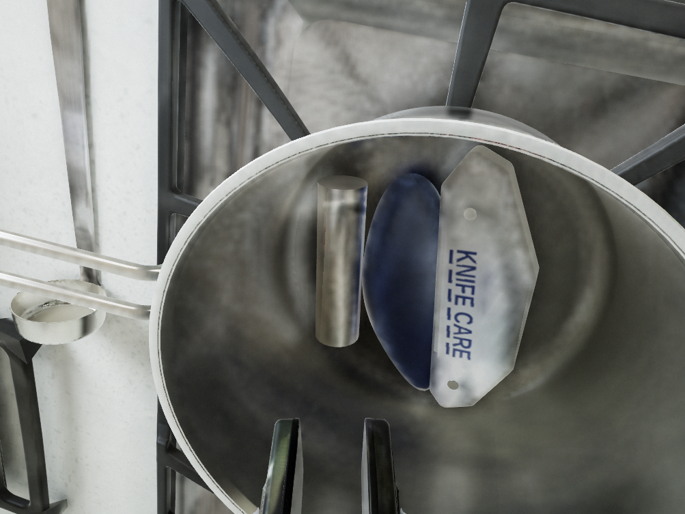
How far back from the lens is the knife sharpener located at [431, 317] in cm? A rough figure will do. around 23 centimeters
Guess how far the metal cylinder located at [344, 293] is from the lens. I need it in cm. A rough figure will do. around 24 centimeters
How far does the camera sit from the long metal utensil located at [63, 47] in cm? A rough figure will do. around 29 centimeters
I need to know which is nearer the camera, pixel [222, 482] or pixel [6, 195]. pixel [222, 482]
